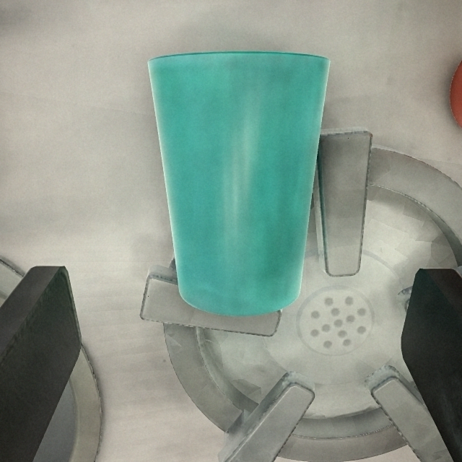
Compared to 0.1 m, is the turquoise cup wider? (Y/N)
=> N
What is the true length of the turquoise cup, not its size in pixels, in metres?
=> 0.07 m
